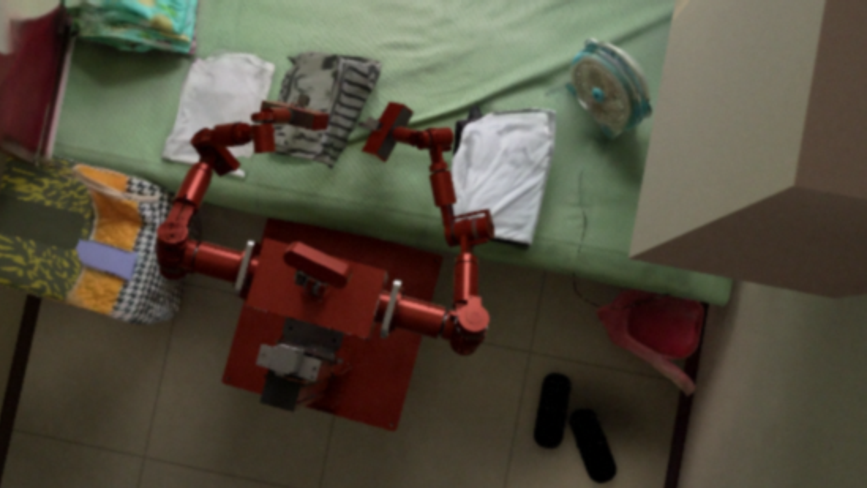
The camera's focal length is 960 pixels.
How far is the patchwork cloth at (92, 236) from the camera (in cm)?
280.5
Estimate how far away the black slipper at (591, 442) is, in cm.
310.2
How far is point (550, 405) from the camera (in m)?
3.138
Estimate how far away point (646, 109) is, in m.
2.592
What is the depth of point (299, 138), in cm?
281.2
